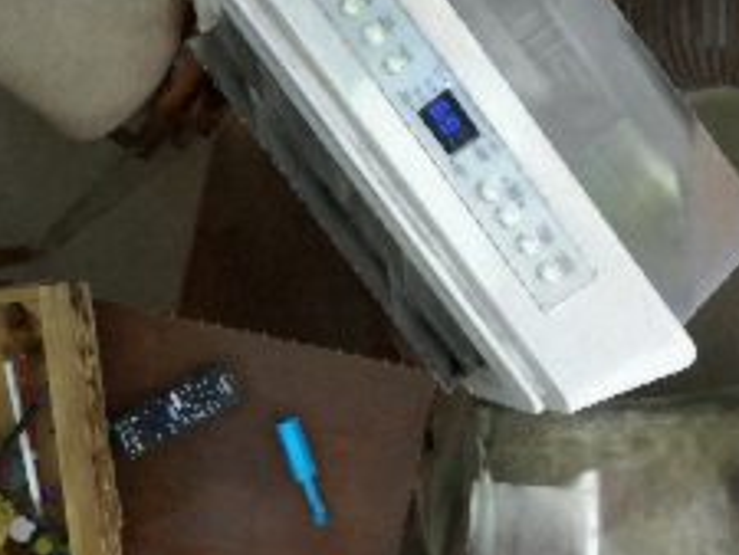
Query: camera distance: the point at (64, 47) less than the point at (353, 221)? (yes/no)
Result: No
Query: depth from camera for the point at (185, 543)
Tell me briefly.
Result: Roughly 84.0 centimetres.
Query: The point at (241, 356) — depth? Answer in a sentence.
Result: The camera is 82.8 centimetres from the point at (241, 356).
Query: 60 centimetres: is the point at (727, 106) farther than that from the camera? (yes/no)
Result: Yes
